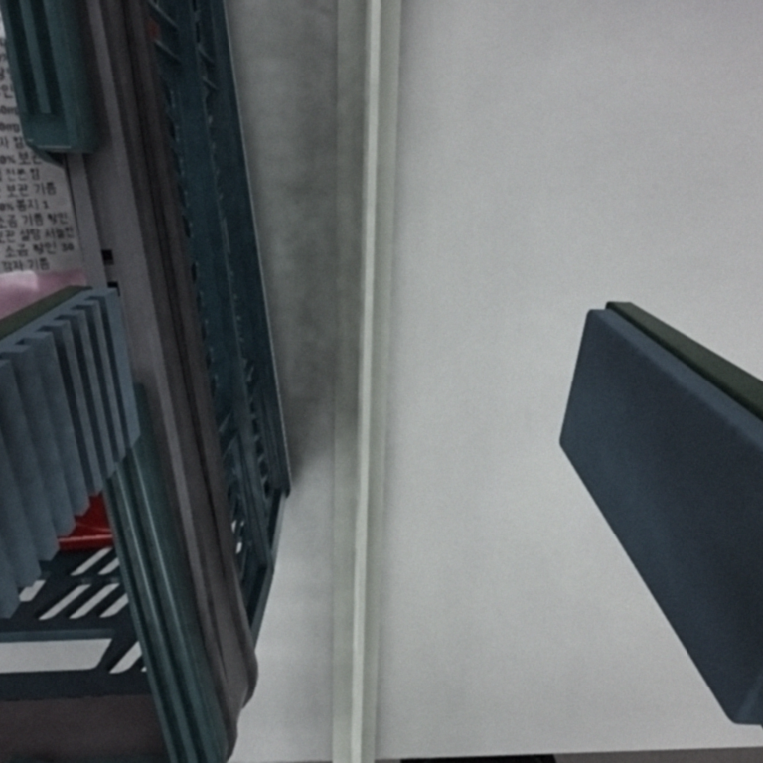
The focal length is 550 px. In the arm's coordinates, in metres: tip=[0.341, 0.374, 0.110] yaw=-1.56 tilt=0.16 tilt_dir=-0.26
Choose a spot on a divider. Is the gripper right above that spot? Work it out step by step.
Divider: at (369, 367)
Going straight down, the gripper lands at: (338, 264)
Error right in the image ≈ 0.014 m
Error up in the image ≈ -0.040 m
Image right, in the arm's axes = (cos(yaw), sin(yaw)) = (cos(-1.56), sin(-1.56)) = (0.011, -1.000)
Image up, in the arm's axes = (-sin(yaw), cos(yaw)) = (1.000, 0.011)
Move = error right * image right + error up * image up = 0.014 * (0.011, -1.000) + (-0.040) * (1.000, 0.011) = (-0.040, -0.014) m
Goal = tip + move = (0.341, 0.374) + (-0.040, -0.014) = (0.301, 0.360) m
Distance to move = sqrt((-0.040)^2 + (-0.014)^2) = 0.042 m
Lined up (within 0.02 m)? 0.042 >= 0.02, so no
